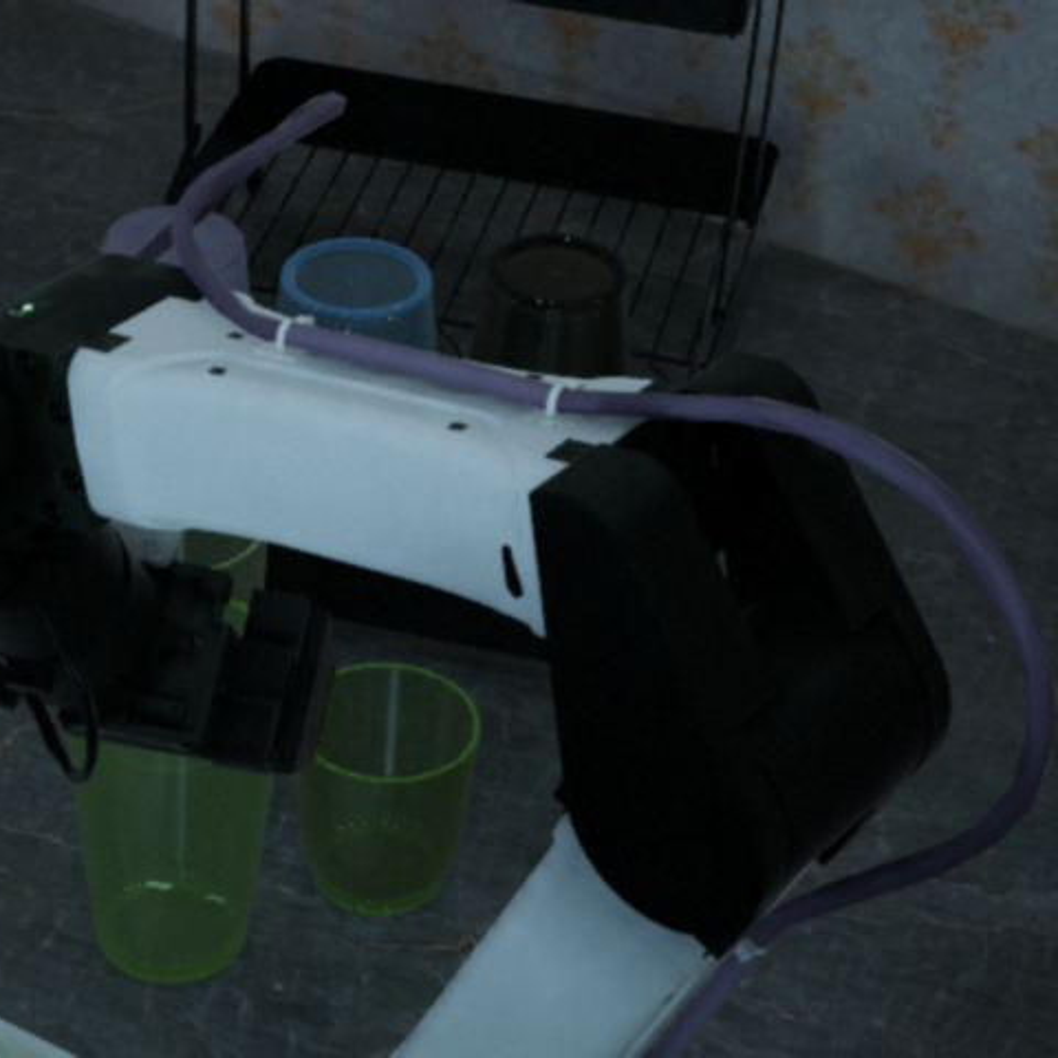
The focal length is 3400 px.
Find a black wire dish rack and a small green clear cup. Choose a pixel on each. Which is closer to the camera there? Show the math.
Black wire dish rack: pixel (461, 133), depth ≈ 179.3 cm
Small green clear cup: pixel (397, 816), depth ≈ 132.1 cm
Depths: 132.1 < 179.3
Closer to the camera: small green clear cup
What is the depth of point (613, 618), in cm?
84.5
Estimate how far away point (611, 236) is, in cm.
180.1
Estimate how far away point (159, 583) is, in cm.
115.0
